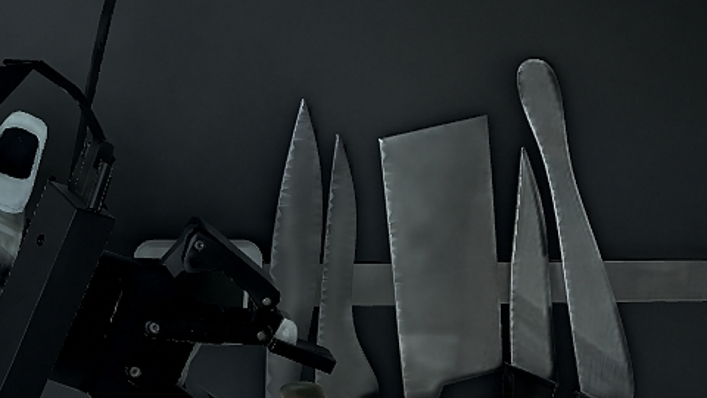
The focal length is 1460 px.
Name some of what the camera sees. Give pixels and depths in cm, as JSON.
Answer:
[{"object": "knife", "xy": [352, 389], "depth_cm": 93.9}, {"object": "magnetic strip", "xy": [656, 279], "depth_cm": 96.9}]

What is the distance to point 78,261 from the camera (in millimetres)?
632

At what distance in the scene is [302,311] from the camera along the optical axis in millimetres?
916

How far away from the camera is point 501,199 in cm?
93.6

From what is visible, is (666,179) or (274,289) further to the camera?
(666,179)

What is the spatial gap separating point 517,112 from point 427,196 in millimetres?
78

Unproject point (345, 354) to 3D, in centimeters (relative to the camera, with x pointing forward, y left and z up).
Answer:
(93.1, 0.5, -9.9)

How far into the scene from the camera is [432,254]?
0.925 m

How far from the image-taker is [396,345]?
947 mm

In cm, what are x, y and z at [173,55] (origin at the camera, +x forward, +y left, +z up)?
(86.2, 10.7, 8.5)

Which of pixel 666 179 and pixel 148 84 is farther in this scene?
pixel 666 179

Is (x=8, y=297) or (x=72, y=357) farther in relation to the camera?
(x=72, y=357)

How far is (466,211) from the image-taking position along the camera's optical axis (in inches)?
36.33

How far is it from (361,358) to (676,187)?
0.768ft

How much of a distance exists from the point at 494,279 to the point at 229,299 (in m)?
0.176

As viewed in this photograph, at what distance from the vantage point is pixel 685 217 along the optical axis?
970 millimetres

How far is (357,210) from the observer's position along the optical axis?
915 mm

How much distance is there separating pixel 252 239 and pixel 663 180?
0.891 feet
